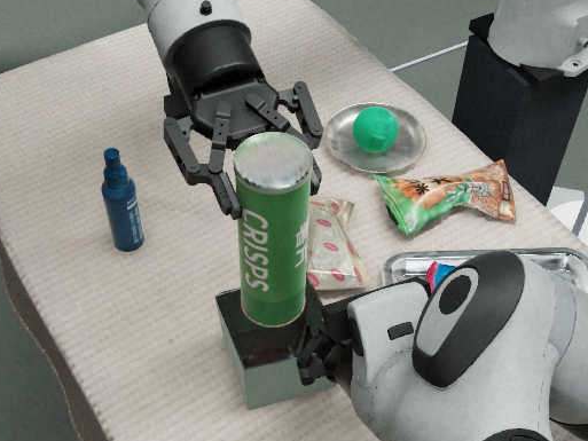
In camera coordinates, the green chip can at (280,297) has a depth of 31.1 inches.
In camera coordinates, the green ball at (381,133) has a depth of 43.7 inches.
In camera coordinates, the snack bag at (410,211) has a depth of 41.0 inches.
In camera coordinates, the blue bottle at (127,215) has a depth of 38.7 inches.
In camera coordinates, pixel (475,131) has a depth of 55.8 inches.
In camera coordinates, pixel (274,243) has a depth of 28.6 inches.
The camera depth at pixel (518,105) is 50.6 inches.
